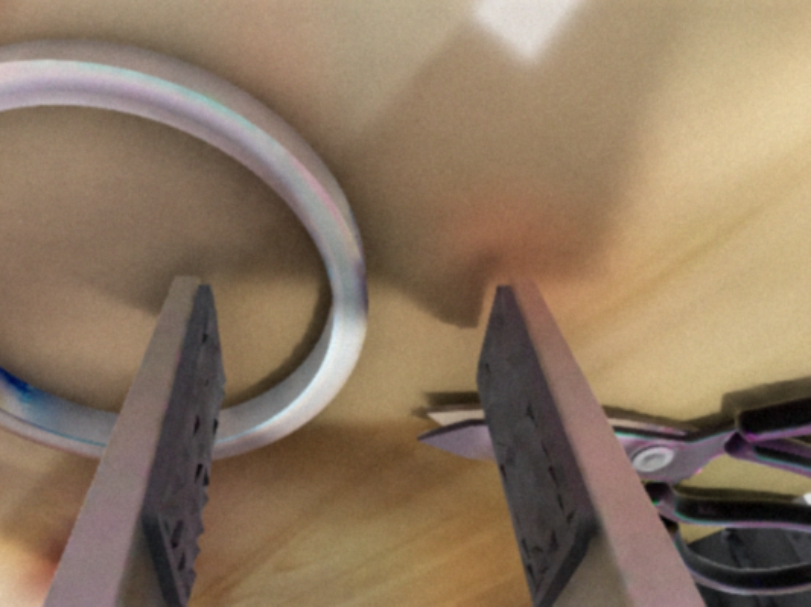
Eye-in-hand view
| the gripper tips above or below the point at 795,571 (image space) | above |
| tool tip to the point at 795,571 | 17.5 centimeters |
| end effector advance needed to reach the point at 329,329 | 0.8 centimeters |
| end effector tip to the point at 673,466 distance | 9.5 centimeters |
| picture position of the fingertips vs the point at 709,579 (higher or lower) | higher |
